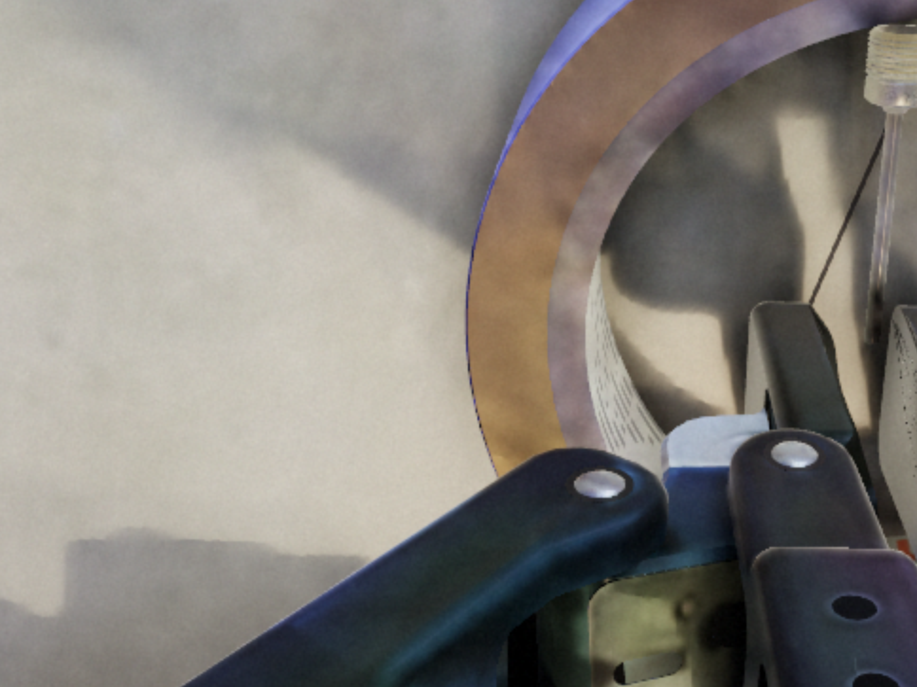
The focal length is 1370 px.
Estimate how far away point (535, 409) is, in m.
0.148
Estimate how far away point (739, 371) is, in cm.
17.3
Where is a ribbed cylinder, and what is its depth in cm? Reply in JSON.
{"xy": [895, 48], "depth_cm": 15.0}
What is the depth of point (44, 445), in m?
0.177
